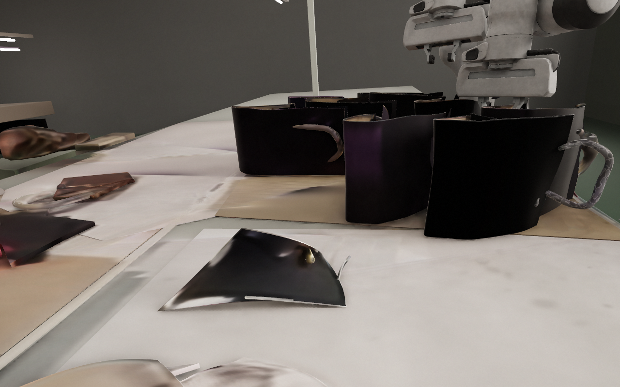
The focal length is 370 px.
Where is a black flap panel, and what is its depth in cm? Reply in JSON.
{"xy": [247, 270], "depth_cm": 55.1}
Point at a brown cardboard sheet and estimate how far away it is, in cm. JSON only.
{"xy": [329, 205], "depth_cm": 91.1}
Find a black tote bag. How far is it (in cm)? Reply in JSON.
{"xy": [315, 132], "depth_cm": 111.1}
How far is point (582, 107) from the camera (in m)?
0.756
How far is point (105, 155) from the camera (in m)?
1.707
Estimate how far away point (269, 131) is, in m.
1.143
